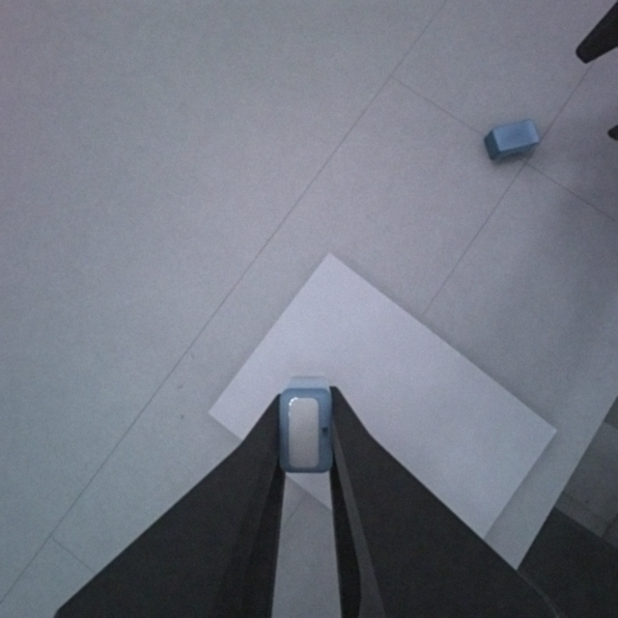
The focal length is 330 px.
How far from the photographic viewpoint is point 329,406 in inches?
3.48

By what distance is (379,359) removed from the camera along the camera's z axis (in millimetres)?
170

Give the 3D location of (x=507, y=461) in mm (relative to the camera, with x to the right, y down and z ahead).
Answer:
(99, 76, 165)

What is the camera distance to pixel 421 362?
0.170 metres

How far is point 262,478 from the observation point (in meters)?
0.067

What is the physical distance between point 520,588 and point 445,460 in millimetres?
140

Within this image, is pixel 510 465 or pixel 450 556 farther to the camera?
pixel 510 465

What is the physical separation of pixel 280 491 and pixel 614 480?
0.819 m

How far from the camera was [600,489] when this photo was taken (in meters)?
0.610

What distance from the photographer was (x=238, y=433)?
0.546 feet

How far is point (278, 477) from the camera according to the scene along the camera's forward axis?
95mm

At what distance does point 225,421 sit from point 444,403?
0.112m

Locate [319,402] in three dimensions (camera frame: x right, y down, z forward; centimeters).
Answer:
(0.3, 2.5, 8.8)

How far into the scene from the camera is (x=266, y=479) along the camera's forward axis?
7.1 cm

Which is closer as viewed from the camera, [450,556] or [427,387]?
[450,556]

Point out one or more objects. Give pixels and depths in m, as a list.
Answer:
- small blue block [523, 142]: 0.176 m

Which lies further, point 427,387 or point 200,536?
point 427,387
